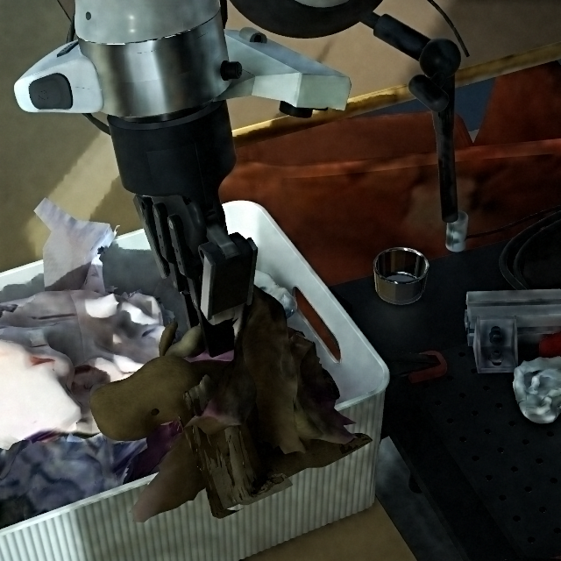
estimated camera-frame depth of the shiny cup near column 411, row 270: 1.42 m.
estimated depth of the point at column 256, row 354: 0.95 m.
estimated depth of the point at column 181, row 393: 0.88 m.
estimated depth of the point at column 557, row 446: 1.23 m.
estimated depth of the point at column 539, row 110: 2.02 m.
